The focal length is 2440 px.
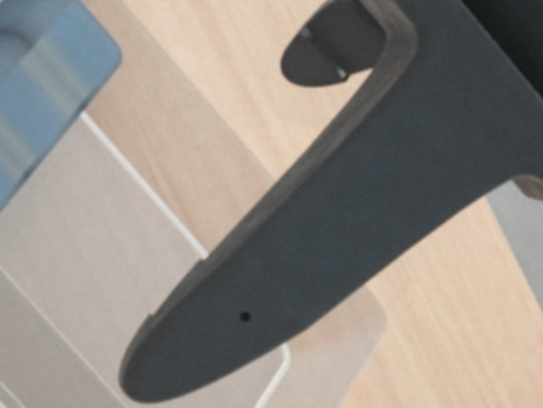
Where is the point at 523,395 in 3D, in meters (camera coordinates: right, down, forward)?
(0.049, 0.037, 0.471)

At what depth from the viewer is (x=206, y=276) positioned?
12.77 inches

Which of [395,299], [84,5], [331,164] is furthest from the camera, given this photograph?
[395,299]

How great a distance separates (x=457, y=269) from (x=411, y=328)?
2.0 cm

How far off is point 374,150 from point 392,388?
134mm

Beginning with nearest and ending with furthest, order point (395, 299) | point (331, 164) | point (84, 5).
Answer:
point (331, 164)
point (84, 5)
point (395, 299)

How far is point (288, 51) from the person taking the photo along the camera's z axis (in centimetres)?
40.4

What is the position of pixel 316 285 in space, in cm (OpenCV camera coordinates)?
(0.6, 1.1, 32.3)

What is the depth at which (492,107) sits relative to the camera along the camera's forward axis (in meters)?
0.323

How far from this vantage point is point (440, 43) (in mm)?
320

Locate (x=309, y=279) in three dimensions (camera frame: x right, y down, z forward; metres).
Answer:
(0.005, 0.010, 0.322)

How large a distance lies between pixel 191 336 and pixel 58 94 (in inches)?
2.83

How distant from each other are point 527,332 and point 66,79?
0.131 metres

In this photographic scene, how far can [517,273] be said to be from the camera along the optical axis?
48.1 centimetres

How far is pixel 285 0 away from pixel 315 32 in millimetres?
60

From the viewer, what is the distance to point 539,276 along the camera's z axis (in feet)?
5.462

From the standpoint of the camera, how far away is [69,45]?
0.388 meters

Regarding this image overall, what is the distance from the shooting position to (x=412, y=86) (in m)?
0.321

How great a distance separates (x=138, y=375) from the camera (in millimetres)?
328

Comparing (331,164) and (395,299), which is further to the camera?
(395,299)
